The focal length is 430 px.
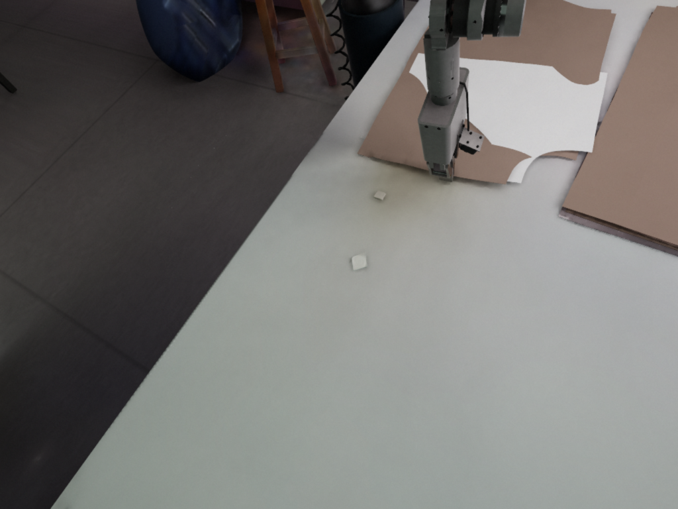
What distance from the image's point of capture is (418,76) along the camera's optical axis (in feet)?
2.972

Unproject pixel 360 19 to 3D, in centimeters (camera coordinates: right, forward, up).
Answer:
(5.0, 100.0, 54.4)

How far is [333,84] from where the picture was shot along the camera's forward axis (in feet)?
7.008

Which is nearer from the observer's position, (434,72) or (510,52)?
(434,72)

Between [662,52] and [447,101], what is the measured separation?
556 mm

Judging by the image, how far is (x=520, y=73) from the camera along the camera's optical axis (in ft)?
2.792

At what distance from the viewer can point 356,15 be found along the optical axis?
1001 mm

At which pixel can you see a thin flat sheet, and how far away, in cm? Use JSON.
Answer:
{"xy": [630, 232], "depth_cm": 64.7}

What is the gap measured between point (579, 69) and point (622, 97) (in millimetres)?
100

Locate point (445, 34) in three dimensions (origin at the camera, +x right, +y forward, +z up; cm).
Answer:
(11.4, 45.9, 23.5)

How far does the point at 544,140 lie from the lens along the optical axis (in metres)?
0.758

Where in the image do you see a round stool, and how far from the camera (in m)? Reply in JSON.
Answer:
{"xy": [312, 16], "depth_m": 1.883}

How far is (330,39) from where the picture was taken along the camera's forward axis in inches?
86.65

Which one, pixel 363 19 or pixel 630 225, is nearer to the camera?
pixel 630 225

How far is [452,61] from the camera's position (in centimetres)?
49.7

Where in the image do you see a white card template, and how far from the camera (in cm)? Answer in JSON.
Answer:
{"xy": [508, 109], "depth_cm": 81.1}

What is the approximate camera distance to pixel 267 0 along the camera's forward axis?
6.584ft

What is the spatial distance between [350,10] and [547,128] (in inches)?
21.33

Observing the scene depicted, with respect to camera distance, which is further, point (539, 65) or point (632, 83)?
point (539, 65)

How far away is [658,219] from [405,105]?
0.478 metres
